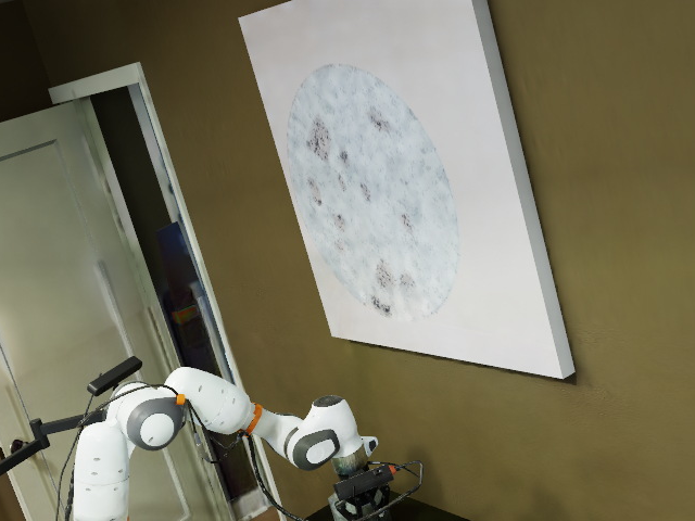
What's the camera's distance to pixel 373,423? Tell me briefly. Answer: Pixel 373,423 appears at a camera distance of 3.00 metres.
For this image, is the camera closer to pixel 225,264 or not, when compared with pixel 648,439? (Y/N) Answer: N
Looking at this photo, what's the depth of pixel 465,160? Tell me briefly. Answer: The camera sees pixel 465,160 at a depth of 2.17 metres.
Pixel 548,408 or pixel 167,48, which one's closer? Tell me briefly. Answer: Depth-wise, of pixel 167,48 and pixel 548,408, the nearer is pixel 548,408.
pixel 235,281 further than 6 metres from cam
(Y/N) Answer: N
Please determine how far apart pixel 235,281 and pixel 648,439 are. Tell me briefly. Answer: Going straight from pixel 235,281 to pixel 648,439 covers 1.68 metres.
